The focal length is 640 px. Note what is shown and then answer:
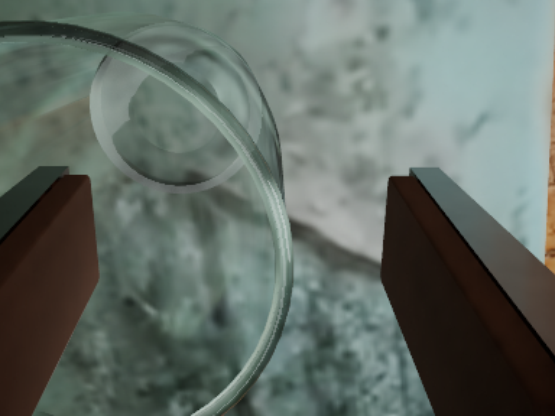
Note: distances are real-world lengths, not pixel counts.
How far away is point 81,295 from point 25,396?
0.065 ft

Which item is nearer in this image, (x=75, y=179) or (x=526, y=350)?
(x=526, y=350)

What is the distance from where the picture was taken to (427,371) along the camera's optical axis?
0.063 metres

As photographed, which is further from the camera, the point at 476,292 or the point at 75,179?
the point at 75,179

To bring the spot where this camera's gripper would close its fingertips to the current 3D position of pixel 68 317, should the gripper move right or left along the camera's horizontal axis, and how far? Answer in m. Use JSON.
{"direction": "left", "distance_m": 0.018}

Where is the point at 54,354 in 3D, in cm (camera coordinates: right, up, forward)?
(-2.3, -1.5, 6.6)

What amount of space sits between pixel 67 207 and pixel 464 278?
0.140 feet

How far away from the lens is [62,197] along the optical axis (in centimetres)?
7.1

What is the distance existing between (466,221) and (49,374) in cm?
4.5

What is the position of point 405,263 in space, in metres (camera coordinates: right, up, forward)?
(0.014, -0.006, 0.072)

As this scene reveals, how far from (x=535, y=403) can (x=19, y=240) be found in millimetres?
46

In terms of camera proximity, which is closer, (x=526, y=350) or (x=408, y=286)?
(x=526, y=350)

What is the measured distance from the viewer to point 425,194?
74 mm

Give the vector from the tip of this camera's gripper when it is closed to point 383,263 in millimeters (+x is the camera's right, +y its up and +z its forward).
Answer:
(19, -5, 1)

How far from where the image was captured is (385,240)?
0.083 meters

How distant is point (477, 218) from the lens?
0.066 meters

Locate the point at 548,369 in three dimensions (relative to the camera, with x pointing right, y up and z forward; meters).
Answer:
(0.018, -0.011, 0.042)

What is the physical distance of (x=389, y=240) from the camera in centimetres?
8.0

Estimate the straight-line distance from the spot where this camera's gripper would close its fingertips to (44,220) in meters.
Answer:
0.027

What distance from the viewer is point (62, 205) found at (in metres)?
0.069

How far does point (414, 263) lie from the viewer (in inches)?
2.68

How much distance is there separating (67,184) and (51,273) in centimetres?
1.5

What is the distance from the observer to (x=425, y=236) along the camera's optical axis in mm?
64
